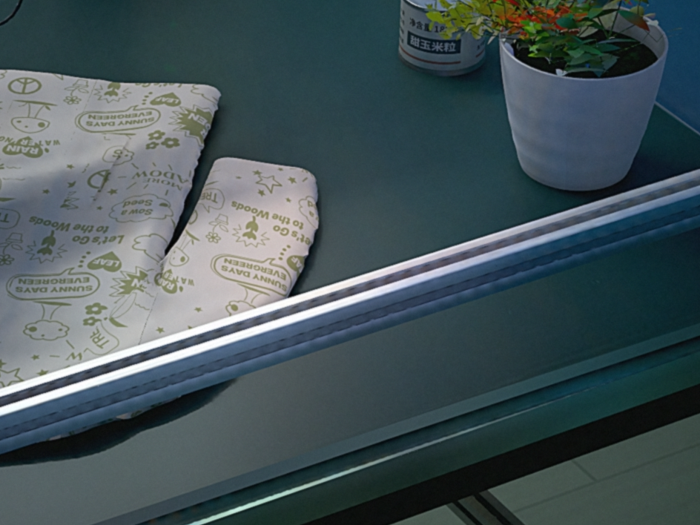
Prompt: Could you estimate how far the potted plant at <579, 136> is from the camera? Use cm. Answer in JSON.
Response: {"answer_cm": 229}

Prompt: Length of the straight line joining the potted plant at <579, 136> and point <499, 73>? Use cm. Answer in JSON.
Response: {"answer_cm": 22}

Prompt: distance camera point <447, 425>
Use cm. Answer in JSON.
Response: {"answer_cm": 209}

